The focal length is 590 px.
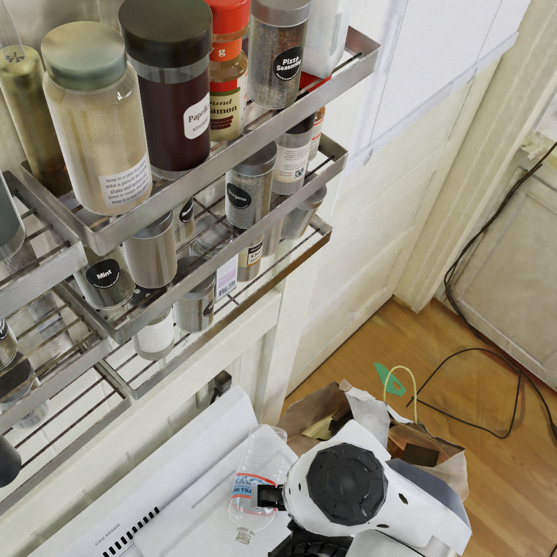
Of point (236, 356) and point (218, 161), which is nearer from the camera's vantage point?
point (218, 161)

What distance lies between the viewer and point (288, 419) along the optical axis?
4.090 ft

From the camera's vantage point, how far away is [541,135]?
64.95 inches

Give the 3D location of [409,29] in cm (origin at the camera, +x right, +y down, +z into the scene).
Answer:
(21.2, -40.3, 95.2)

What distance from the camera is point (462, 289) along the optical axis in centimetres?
223.8

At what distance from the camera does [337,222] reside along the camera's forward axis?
1362 mm

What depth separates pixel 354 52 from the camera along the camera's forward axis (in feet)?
1.780

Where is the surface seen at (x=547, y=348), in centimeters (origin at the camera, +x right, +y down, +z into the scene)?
(96.5, 25.3, 210.9)

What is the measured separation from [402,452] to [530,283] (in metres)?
0.899

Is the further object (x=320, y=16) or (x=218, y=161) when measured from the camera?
(x=320, y=16)

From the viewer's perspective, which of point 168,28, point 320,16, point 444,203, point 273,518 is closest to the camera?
point 168,28

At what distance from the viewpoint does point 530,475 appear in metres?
2.024

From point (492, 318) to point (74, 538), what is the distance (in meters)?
1.769

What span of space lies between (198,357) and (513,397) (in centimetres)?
169.0

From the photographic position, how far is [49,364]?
0.476 metres

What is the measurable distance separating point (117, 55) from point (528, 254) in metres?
1.832

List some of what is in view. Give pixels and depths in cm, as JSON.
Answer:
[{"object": "beige spice jar", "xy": [89, 138], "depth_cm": 34.8}]

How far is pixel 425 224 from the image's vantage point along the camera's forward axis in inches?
79.71
